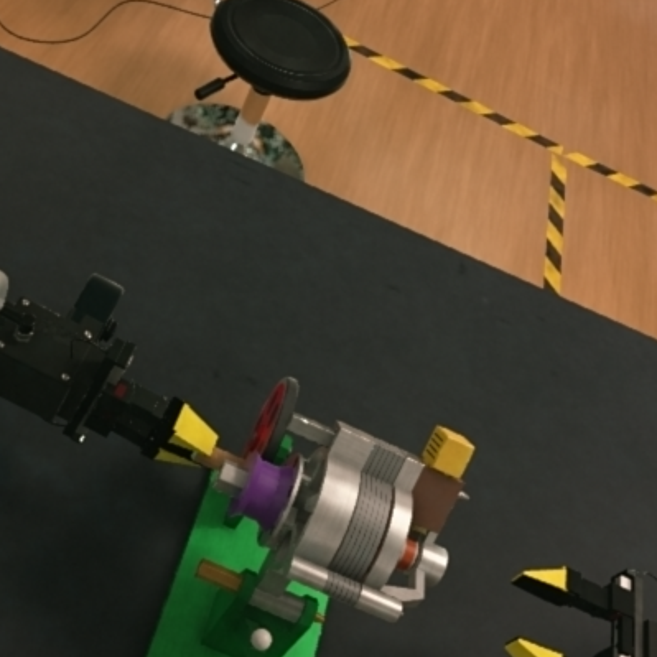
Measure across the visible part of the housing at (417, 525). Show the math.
Real size ~ 10.9 cm
Opposite edges: (388, 620), (435, 469)
Apparent size = sqrt((435 - 388)**2 + (620 - 469)**2) = 158 px
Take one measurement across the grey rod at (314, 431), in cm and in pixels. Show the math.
Real size ~ 3.5 cm
Opposite edges: (287, 419), (332, 439)
Apparent size = sqrt((332 - 287)**2 + (439 - 419)**2) = 49 px
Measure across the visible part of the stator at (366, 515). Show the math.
Real size ~ 11.3 cm
Opposite edges: (338, 600), (391, 445)
Apparent size = sqrt((391 - 338)**2 + (600 - 445)**2) = 164 px
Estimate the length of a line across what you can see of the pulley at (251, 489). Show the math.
Real size ~ 5.8 cm
Opposite edges: (215, 476), (291, 504)
Apparent size = sqrt((291 - 215)**2 + (504 - 476)**2) = 81 px
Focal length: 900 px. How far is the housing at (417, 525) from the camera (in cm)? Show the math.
Distance = focal length * real size / apparent size = 900 * 10.9 / 158 = 62.1 cm
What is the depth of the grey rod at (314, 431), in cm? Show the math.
Distance = focal length * real size / apparent size = 900 * 3.5 / 49 = 64.3 cm
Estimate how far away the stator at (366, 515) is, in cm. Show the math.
Distance = focal length * real size / apparent size = 900 * 11.3 / 164 = 62.0 cm
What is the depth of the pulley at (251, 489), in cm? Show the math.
Distance = focal length * real size / apparent size = 900 * 5.8 / 81 = 64.4 cm
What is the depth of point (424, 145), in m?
2.489
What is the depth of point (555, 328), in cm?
109.0
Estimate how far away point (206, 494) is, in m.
0.799
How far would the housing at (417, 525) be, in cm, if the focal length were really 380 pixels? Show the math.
Distance = focal length * real size / apparent size = 380 * 10.9 / 158 = 26.2 cm
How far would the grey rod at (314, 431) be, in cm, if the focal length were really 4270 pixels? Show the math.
Distance = focal length * real size / apparent size = 4270 * 3.5 / 49 = 305.0 cm
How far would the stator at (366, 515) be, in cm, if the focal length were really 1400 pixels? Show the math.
Distance = focal length * real size / apparent size = 1400 * 11.3 / 164 = 96.5 cm
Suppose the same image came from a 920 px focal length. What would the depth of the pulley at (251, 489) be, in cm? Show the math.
Distance = focal length * real size / apparent size = 920 * 5.8 / 81 = 65.9 cm
